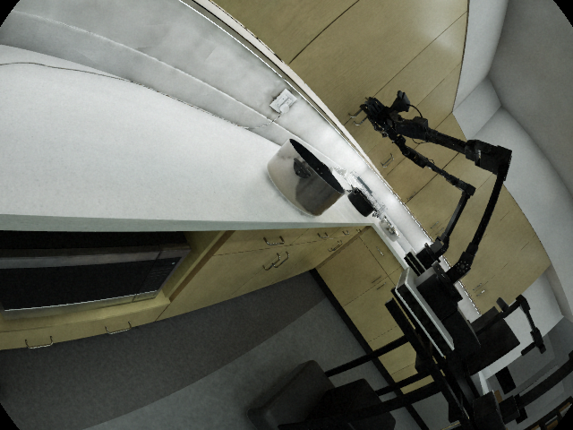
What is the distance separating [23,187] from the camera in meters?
0.17

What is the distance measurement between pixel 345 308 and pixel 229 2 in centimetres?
234.2

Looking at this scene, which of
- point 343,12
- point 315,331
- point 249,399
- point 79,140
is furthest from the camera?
point 315,331

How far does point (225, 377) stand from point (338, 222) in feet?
3.29

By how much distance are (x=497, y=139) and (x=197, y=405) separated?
9.982 feet

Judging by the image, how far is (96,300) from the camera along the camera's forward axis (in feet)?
1.61

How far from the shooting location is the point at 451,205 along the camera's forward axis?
1843 millimetres

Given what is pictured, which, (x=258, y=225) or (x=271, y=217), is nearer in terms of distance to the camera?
(x=258, y=225)

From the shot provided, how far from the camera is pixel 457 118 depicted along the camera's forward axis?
1631 mm

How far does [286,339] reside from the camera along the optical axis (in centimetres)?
152.0

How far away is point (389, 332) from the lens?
1.89 meters

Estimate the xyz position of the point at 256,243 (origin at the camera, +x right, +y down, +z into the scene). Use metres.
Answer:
(-0.100, 0.094, 0.781)

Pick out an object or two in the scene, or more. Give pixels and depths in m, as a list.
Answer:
- pot [303,169]: 0.699 m
- cabinet door [414,76]: 0.864 m
- drawer [110,324]: 0.619 m

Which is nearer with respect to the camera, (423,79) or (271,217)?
(271,217)

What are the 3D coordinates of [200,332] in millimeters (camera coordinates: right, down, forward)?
(-467, 637, 1110)

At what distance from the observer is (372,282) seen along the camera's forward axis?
77.79 inches

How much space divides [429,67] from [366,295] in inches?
74.12

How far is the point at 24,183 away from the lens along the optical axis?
0.574ft
